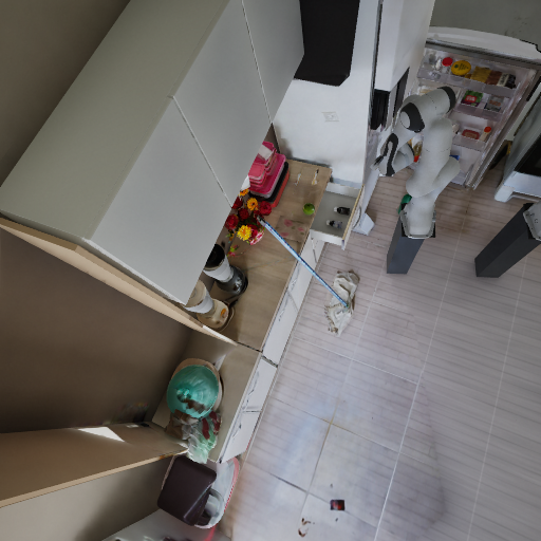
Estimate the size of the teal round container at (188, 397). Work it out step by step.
True span ≈ 26.3 cm
Edge pixels: (188, 414), (199, 359)
Apparent span = √((199 - 188)² + (414 - 359)²) = 56 px
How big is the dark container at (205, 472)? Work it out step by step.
True span ≈ 35.7 cm
Edge pixels: (165, 479), (225, 509)
Apparent span = √((225 - 165)² + (509 - 479)²) = 67 px
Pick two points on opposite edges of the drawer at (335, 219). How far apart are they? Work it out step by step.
True span ≈ 38.0 cm
Edge pixels: (327, 241), (349, 186)
Apparent span = √((349 - 327)² + (241 - 186)²) = 59 px
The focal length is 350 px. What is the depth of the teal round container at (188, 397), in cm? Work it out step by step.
Distance from the camera = focal length · true span / apparent span = 350 · 26.3 / 56 = 164.4 cm
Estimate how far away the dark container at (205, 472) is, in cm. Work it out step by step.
Distance from the camera = focal length · true span / apparent span = 350 · 35.7 / 67 = 186.5 cm
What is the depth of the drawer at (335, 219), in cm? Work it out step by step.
Distance from the camera = focal length · true span / apparent span = 350 · 38.0 / 59 = 225.4 cm
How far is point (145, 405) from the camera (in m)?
1.671
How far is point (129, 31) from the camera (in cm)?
92.1
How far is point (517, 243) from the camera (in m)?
1.986
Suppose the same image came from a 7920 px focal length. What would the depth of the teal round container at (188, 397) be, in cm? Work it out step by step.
Distance from the camera = focal length · true span / apparent span = 7920 · 26.3 / 56 = 3719.6 cm
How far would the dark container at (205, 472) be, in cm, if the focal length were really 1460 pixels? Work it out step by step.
Distance from the camera = focal length · true span / apparent span = 1460 · 35.7 / 67 = 777.9 cm
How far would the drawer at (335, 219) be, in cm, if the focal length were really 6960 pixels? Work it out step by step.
Distance from the camera = focal length · true span / apparent span = 6960 · 38.0 / 59 = 4482.7 cm
